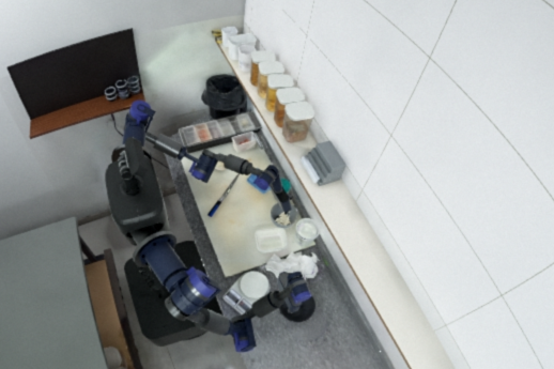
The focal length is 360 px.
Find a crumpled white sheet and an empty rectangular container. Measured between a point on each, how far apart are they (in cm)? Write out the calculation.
Crumpled white sheet: at (295, 262), depth: about 170.8 cm
Empty rectangular container: at (275, 242), depth: about 181.9 cm
Gap in the image plane: about 13.2 cm
Depth gap = 181.9 - 170.8 = 11.1 cm
Straight-line distance = sqrt(gap in the image plane^2 + depth gap^2) = sqrt(13.2^2 + 11.1^2) = 17.2 cm
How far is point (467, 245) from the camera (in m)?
0.907
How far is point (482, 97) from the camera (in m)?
0.733
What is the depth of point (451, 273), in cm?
99.5
